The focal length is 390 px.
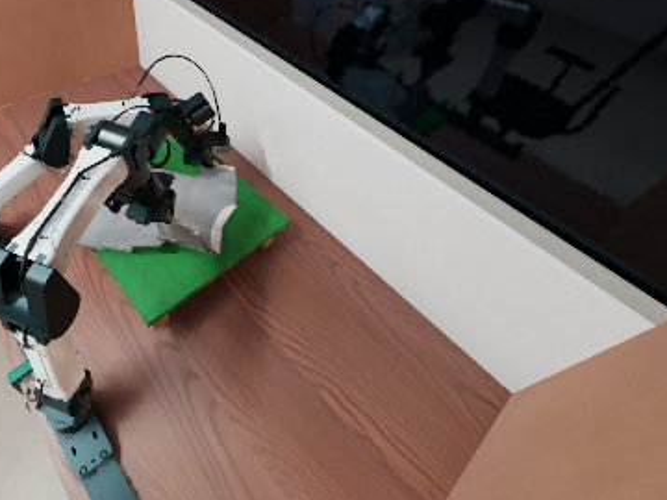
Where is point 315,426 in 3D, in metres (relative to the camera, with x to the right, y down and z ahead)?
(-0.060, 0.345, 0.881)

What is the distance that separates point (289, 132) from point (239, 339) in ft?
1.824

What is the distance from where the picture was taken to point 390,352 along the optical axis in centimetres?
102.4

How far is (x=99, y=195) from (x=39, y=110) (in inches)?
41.16

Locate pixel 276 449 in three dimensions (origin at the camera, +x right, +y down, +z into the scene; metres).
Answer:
(-0.132, 0.376, 0.834)

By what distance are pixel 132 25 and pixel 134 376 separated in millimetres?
1264

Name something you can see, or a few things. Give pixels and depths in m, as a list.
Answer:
- board (141,284): 0.798 m

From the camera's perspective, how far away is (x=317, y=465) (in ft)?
2.776

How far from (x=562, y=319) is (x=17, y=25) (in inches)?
63.78

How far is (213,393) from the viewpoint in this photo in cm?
84.2

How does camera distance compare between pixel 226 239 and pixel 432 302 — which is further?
pixel 432 302

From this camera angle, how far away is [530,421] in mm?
869

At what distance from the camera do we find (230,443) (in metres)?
0.809

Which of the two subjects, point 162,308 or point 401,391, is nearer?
point 162,308

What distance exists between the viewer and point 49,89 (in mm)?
1145

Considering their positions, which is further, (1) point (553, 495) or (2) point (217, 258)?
(2) point (217, 258)

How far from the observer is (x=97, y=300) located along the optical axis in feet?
2.786

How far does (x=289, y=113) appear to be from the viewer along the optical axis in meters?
0.997
